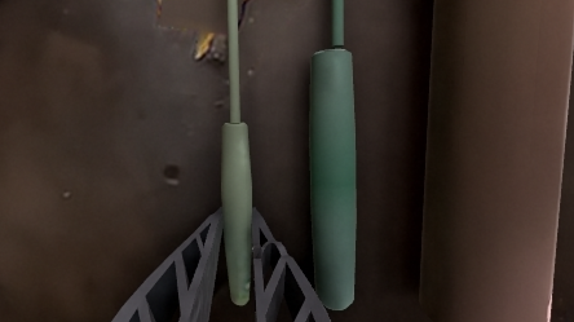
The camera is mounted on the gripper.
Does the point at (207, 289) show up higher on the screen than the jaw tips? no
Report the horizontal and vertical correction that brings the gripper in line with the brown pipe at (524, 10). 76 mm right, then 66 mm up
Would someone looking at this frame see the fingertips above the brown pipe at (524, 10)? no
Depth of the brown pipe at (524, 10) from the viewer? 68 mm
